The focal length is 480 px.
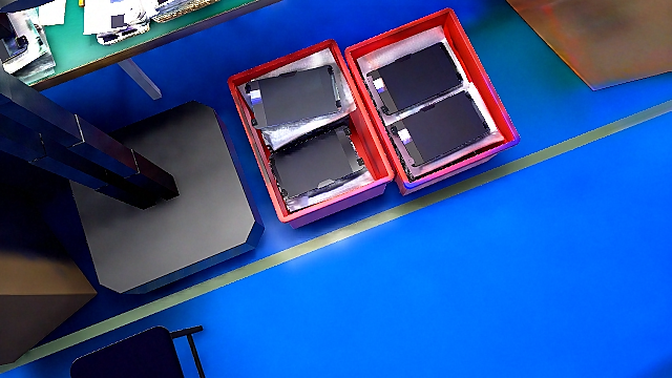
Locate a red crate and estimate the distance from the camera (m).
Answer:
[379, 168], 1.848 m

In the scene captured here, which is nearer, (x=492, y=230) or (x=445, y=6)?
(x=492, y=230)

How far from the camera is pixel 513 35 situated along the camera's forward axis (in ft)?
7.07

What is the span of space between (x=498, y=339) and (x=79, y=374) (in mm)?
1490

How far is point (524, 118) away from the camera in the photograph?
6.795 feet

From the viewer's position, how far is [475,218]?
6.504 ft

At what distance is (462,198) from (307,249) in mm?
686

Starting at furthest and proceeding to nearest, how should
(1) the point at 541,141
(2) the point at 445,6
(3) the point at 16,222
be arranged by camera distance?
(2) the point at 445,6, (1) the point at 541,141, (3) the point at 16,222

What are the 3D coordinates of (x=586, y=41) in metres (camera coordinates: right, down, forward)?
(1.124, -0.662, 2.132)

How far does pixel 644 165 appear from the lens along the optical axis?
6.612ft

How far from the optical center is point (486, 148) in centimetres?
197.7

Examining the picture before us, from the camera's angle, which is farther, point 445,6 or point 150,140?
point 445,6

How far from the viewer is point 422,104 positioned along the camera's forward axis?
6.075ft

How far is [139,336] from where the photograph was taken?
1475mm

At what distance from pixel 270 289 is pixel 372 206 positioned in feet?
1.78

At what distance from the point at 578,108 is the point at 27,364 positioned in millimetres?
2525

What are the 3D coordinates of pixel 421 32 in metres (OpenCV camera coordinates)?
(0.341, -0.625, 1.892)

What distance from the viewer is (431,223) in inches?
78.06
